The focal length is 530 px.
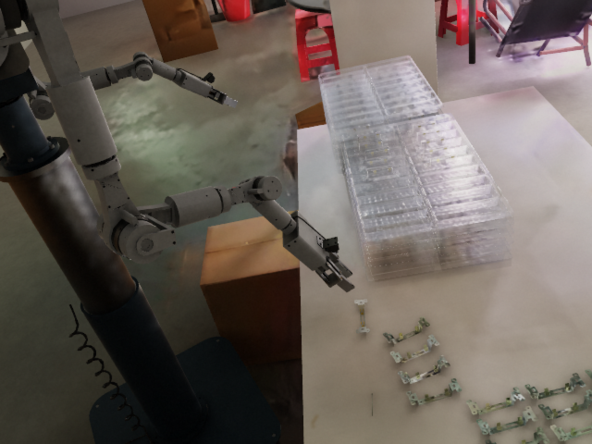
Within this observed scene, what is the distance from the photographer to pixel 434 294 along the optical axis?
1.257m

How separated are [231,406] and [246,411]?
0.056 metres

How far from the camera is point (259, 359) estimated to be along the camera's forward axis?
2.102m

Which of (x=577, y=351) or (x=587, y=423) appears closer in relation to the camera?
(x=587, y=423)

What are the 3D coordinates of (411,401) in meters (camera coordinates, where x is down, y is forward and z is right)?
(0.346, 1.017, 0.221)

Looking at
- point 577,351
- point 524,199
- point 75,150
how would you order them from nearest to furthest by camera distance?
point 75,150 → point 577,351 → point 524,199

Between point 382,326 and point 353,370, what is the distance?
0.136m

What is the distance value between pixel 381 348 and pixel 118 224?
2.125 feet

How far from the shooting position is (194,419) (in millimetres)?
1623

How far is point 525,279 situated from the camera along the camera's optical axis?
1.239 meters

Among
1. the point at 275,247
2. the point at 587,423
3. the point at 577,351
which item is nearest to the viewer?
the point at 587,423

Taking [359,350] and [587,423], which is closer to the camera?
[587,423]

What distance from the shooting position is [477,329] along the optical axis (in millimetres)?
1152

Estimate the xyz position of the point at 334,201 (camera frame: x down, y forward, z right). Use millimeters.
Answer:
(-65, 1647, 119)

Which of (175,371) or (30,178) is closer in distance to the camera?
(30,178)

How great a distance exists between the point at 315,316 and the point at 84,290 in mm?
558

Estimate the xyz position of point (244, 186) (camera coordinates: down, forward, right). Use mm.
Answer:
(-67, 997, -97)

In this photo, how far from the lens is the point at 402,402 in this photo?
104.6 cm

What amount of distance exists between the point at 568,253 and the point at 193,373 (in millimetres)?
1231

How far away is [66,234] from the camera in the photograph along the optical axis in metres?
1.156

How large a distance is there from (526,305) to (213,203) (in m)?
0.736

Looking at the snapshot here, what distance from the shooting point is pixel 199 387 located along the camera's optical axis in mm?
1771

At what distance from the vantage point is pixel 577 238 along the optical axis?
1.315 meters
